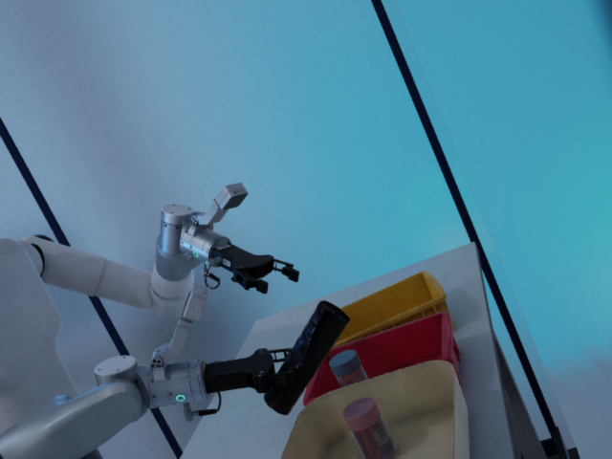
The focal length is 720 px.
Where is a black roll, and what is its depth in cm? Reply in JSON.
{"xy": [322, 321], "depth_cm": 98.3}
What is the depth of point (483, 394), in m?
1.066
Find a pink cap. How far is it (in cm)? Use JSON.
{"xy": [357, 414], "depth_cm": 99.1}
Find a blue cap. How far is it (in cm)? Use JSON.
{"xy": [351, 364], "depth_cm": 117.1}
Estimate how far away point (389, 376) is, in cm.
107.9
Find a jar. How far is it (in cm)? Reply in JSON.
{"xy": [381, 447], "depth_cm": 99.6}
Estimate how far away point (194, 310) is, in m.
0.962
